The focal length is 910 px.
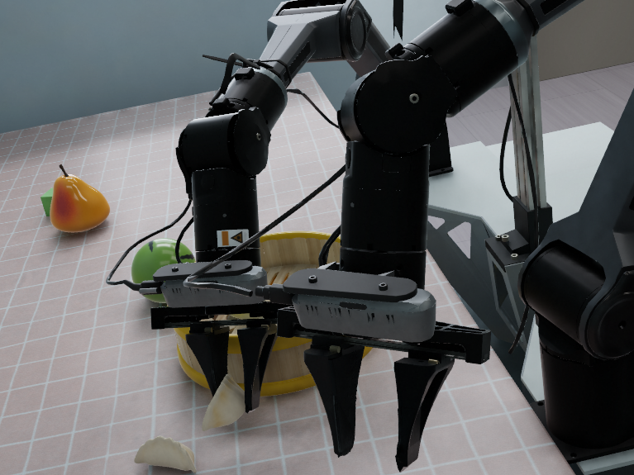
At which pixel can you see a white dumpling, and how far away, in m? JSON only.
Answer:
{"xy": [219, 411], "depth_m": 0.772}

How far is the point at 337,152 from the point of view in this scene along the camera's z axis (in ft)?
4.611

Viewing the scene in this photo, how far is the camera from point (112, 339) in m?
1.007

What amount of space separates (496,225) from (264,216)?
31.3 cm

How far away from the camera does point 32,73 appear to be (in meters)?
1.790

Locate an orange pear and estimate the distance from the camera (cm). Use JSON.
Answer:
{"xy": [83, 201], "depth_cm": 125.7}

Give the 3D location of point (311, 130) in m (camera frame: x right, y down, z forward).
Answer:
(-0.010, -0.177, 1.511)

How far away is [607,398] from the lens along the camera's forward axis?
72.2 centimetres

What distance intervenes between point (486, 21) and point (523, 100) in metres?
0.382

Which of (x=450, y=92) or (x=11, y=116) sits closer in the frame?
(x=450, y=92)

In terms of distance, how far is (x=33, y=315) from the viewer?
1.088 m

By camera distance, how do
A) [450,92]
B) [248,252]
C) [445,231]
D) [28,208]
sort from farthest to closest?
[28,208], [445,231], [248,252], [450,92]

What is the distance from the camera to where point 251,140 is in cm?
78.7

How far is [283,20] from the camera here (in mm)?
957

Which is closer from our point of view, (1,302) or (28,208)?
(1,302)

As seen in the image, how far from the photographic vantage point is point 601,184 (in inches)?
27.55

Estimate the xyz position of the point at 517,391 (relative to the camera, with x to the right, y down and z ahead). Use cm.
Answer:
(17.8, 13.6, 82.0)

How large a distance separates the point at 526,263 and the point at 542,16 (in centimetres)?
22.0

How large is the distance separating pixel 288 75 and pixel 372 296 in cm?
41.8
